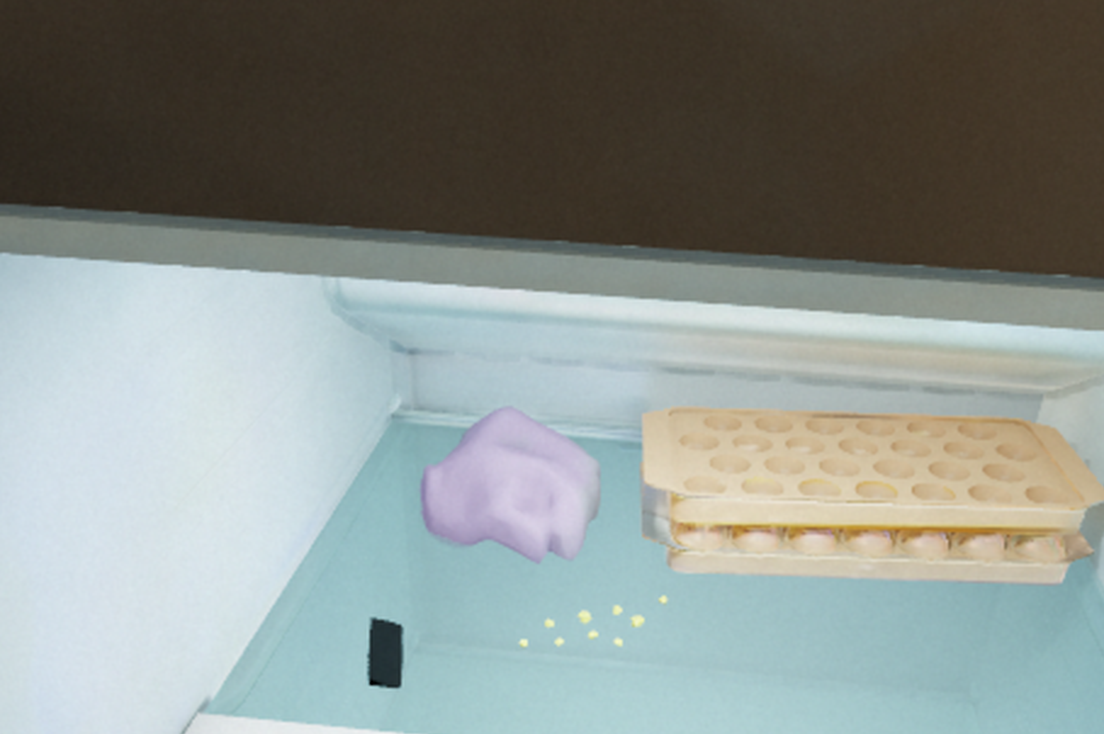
- Compared to 19 centimeters, is the purple cloth wider?
= no
